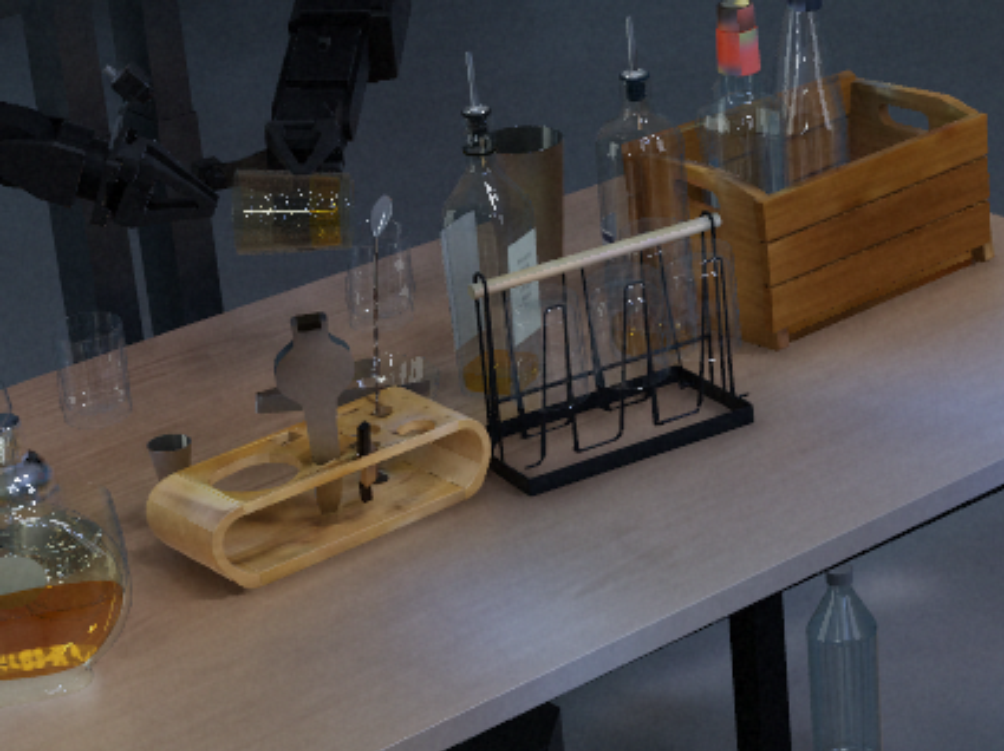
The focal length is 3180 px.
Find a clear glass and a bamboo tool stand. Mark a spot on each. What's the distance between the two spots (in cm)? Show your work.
Clear glass: at (79, 338), depth ≈ 291.1 cm
Bamboo tool stand: at (239, 539), depth ≈ 263.8 cm
Difference in the image plane ≈ 26.1 cm
Depth difference = 291.1 − 263.8 = 27.3 cm
Distance = √(difference in the image plane² + depth difference²) = √(26.1² + 27.3²) = 37.8 cm
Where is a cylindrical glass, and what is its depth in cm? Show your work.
Location: (322, 209)
Edges: (231, 212), (356, 212)
Apparent span = 356 − 231 = 125 px
Real span ≈ 11.5 cm
Distance from the camera = focal length × real span / apparent span = 3180 × 11.5 / 125 = 292.6 cm
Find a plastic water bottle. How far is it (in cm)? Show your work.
Location: (837, 648)
Edges: (810, 684), (880, 680)
Apparent span = √((880 − 810)² + (684 − 680)²) = 70 px
Real span ≈ 8.2 cm
Distance from the camera = focal length × real span / apparent span = 3180 × 8.2 / 70 = 372.5 cm
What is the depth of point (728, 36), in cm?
290.8
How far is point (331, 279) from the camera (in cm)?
319.7
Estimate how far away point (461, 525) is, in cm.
266.5
